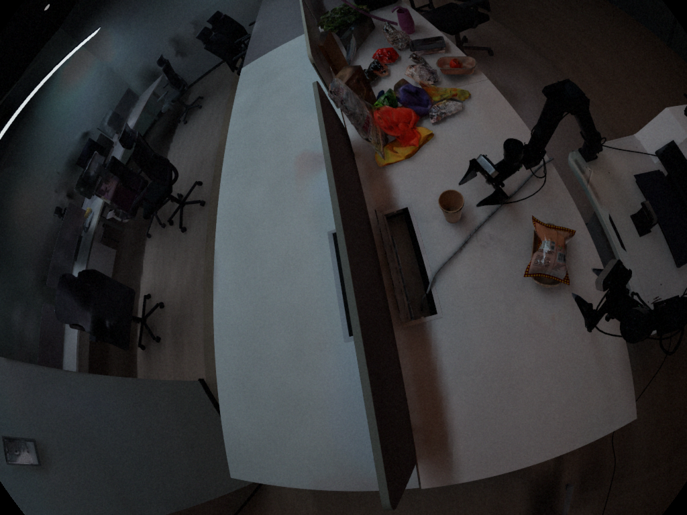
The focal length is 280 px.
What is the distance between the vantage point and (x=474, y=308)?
742mm

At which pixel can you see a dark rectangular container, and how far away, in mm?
[431, 45], 1178 mm

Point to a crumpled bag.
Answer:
(400,38)

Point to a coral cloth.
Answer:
(398, 127)

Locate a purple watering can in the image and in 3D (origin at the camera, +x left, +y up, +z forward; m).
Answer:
(406, 18), at (-0.362, 1.366, 1.179)

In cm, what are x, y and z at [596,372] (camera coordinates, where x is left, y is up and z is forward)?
(-71.7, -32.6, 52.3)

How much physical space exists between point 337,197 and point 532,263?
0.54m

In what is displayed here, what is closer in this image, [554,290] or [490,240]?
[554,290]

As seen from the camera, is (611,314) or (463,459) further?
(463,459)

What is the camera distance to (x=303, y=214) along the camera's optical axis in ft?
3.59

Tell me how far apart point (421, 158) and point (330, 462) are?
1.10m

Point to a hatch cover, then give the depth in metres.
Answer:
[390,252], 0.876 metres

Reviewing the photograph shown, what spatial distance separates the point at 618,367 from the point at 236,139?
80.08 inches

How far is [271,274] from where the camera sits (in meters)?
1.06

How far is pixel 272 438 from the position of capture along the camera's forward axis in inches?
32.87

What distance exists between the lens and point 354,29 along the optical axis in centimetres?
129.5

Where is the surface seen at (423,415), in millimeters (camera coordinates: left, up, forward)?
(-228, -449, 696)

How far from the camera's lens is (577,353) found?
0.57 meters

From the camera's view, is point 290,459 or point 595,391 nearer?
point 595,391

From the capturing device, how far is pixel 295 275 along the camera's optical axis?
3.330 ft

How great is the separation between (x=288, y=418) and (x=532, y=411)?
767 mm

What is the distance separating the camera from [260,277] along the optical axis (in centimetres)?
107.8
